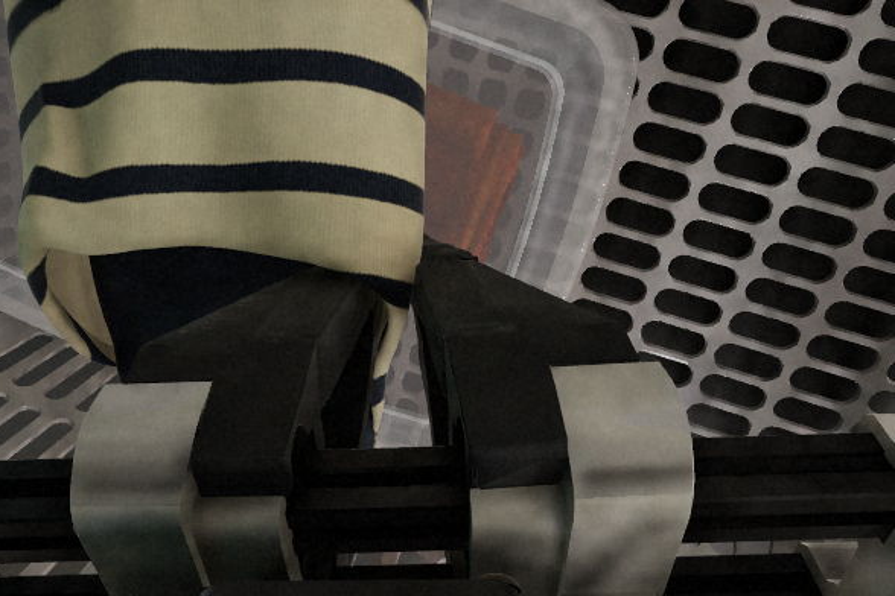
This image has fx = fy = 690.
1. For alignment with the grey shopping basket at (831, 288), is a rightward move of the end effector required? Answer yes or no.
yes
